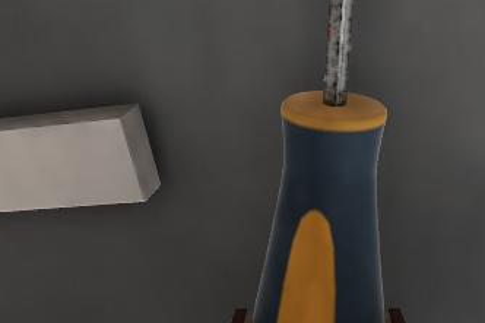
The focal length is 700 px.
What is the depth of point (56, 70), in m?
0.23
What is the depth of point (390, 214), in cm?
22.9
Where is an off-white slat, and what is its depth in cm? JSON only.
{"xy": [27, 160], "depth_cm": 22.9}
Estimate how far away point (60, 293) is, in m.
0.27
